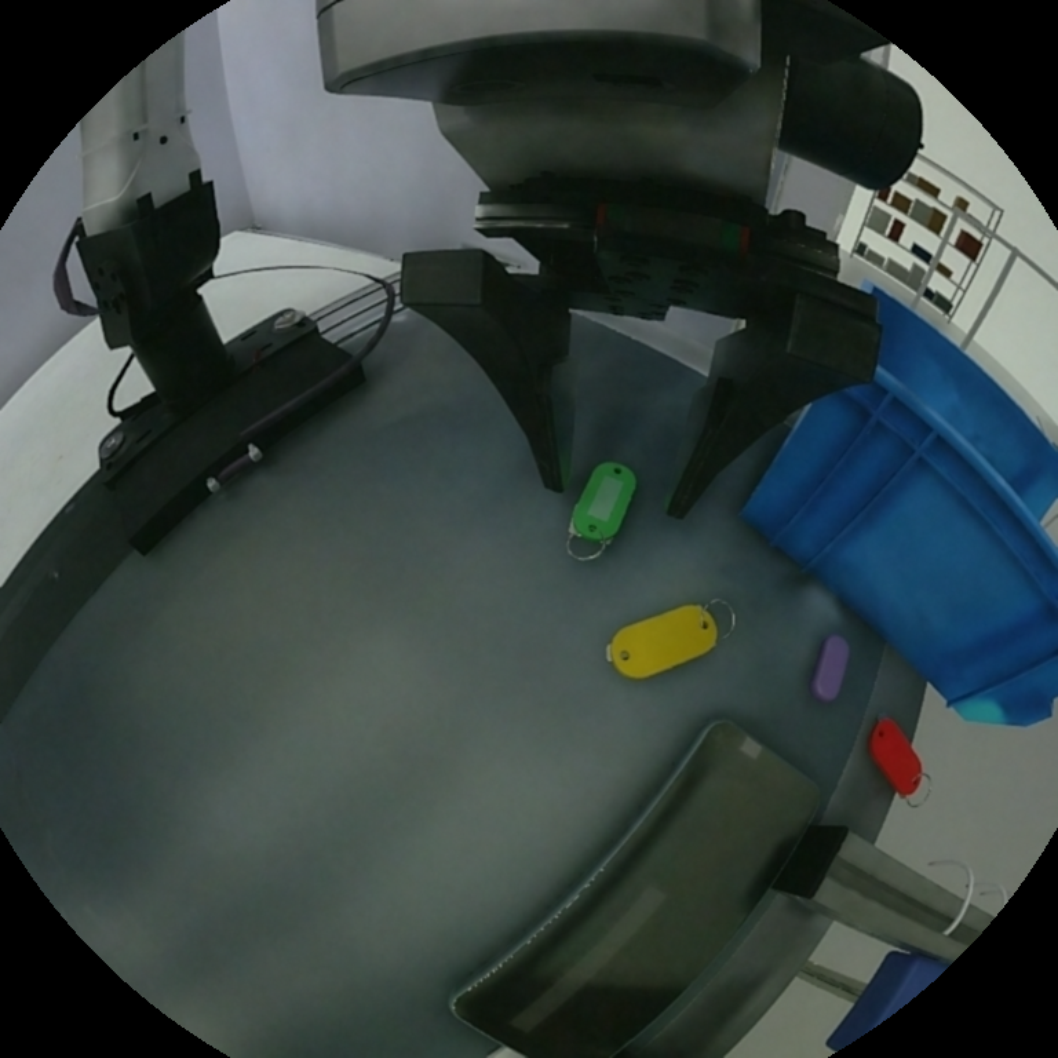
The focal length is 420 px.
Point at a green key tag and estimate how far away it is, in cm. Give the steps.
Pixel: (602, 506)
Endpoints: (577, 503), (621, 521)
Span in the image = sqrt((621 - 577)^2 + (521 - 503)^2) = 48 px
True span ≈ 2.2 cm
Depth = focal length * true span / span in the image = 420 * 2.2 / 48 = 19.3 cm
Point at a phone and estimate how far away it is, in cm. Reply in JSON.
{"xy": [606, 980], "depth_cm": 8.2}
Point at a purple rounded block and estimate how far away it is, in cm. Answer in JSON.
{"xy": [831, 670], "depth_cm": 14.6}
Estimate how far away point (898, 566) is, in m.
0.14
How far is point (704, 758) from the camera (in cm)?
12.9
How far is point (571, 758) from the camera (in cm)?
13.8
